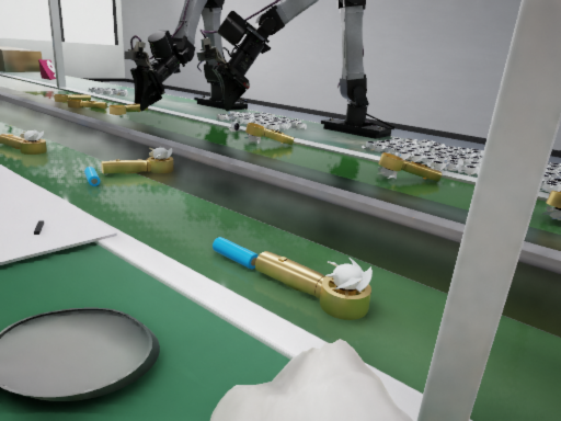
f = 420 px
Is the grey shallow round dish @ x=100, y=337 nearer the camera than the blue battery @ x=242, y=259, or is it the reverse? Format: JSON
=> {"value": "grey shallow round dish"}
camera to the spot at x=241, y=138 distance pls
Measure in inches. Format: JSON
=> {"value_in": 45.4}
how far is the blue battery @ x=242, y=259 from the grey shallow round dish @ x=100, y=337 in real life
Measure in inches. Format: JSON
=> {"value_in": 7.1}
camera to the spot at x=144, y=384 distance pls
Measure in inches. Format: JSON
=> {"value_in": 11.6}
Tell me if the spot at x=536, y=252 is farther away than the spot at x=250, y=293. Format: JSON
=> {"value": true}
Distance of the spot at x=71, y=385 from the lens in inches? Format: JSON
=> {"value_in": 10.7}
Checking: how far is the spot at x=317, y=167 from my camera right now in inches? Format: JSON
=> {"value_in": 36.2}
